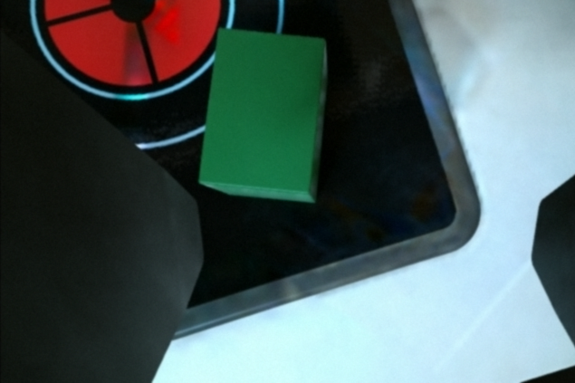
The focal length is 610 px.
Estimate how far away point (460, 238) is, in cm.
18.0
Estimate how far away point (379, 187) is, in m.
0.181
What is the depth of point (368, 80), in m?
0.185
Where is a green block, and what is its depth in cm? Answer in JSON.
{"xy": [261, 150], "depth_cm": 14.2}
